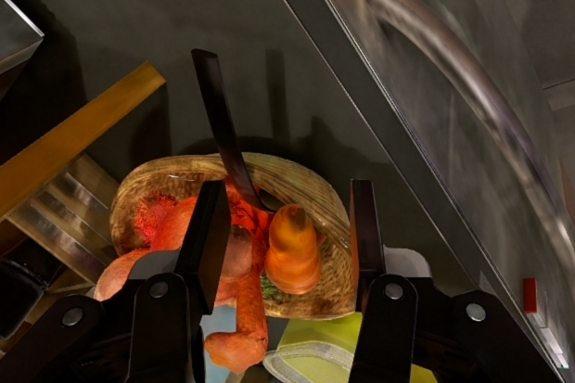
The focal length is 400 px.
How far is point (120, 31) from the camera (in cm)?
27.0
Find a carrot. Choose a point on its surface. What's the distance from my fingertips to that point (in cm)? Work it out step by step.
Where the fingertips would meet: pixel (290, 195), depth ~ 13.9 cm
Carrot: pixel (299, 257), depth ~ 20.8 cm
Forward = object depth - fingertip depth = 20.8 - 13.9 = 6.9 cm
Right of the fingertips ~ 0.0 cm
Down from the fingertips ~ 3.9 cm
Total distance = sqrt(forward**2 + right**2 + down**2) = sqrt(6.9**2 + 0.0**2 + 3.9**2) = 7.9 cm
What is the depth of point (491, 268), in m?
0.35
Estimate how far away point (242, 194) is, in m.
0.23
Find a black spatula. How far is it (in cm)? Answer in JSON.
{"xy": [223, 129], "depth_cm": 18.6}
